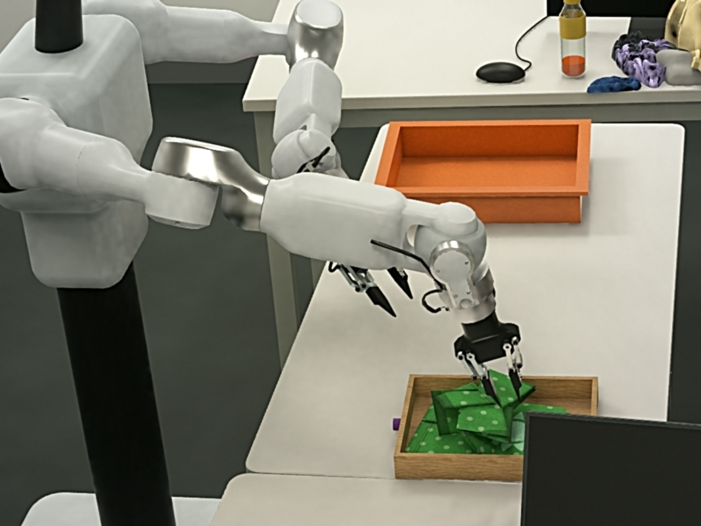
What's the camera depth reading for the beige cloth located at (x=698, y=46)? 12.1 feet
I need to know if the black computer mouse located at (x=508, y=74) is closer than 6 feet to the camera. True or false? False
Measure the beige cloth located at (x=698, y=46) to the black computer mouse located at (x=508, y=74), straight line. 1.2 feet
